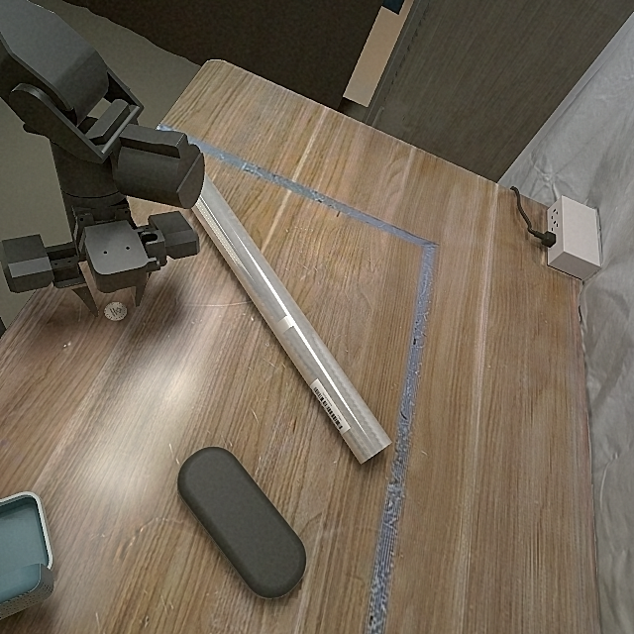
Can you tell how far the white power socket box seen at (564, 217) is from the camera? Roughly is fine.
About 34 inches
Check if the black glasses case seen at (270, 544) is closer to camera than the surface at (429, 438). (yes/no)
Yes
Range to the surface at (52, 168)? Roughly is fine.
About 67 inches
